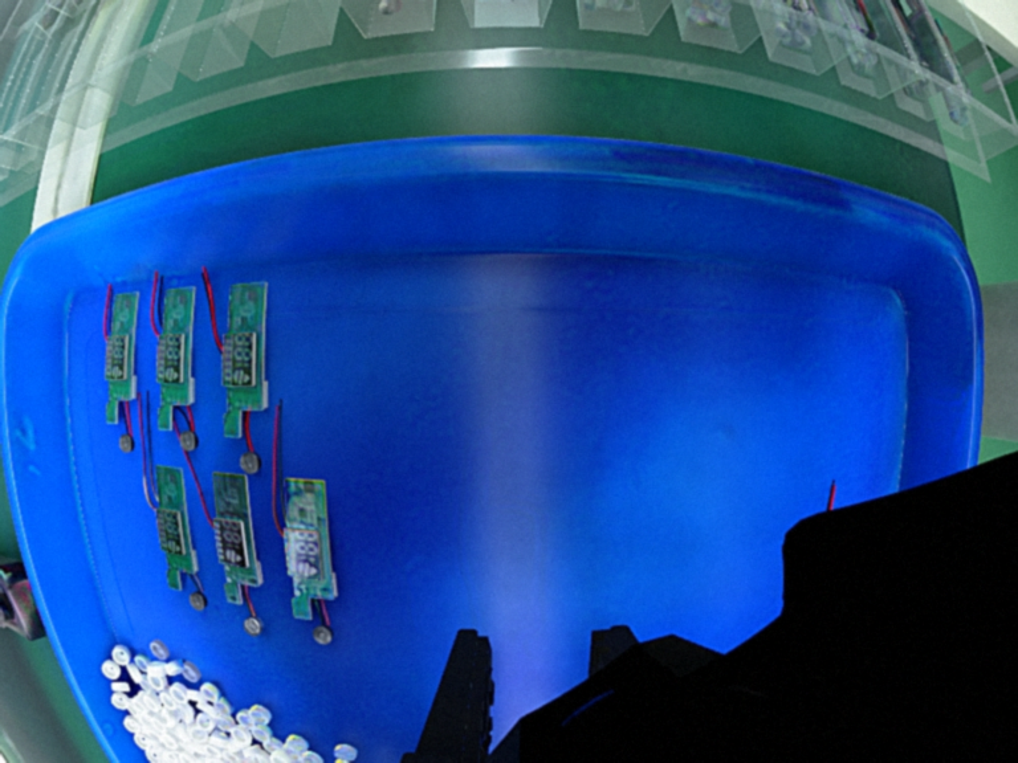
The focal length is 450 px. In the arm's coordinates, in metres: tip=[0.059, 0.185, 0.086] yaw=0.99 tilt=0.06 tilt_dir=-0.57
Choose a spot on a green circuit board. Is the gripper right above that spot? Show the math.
Green circuit board: at (180, 539)
Where the gripper would land: (533, 578)
Offset right in the image ≈ -0.107 m
Offset up in the image ≈ 0.004 m
Image right, in the arm's axes = (cos(yaw), sin(yaw)) = (cos(0.99), sin(0.99)) = (0.549, 0.836)
Image up, in the arm's axes = (-sin(yaw), cos(yaw)) = (-0.836, 0.549)
Move = offset right × image right + offset up × image up = -0.107 × (0.549, 0.836) + 0.004 × (-0.836, 0.549) = (-0.062, -0.087) m
Goal = tip + move = (0.059, 0.185) + (-0.062, -0.087) = (-0.003, 0.098) m
Length of the move = √((-0.062)² + (-0.087)²) = 0.107 m
Lined up (within 0.02 m)? 0.107 ≥ 0.02, so no
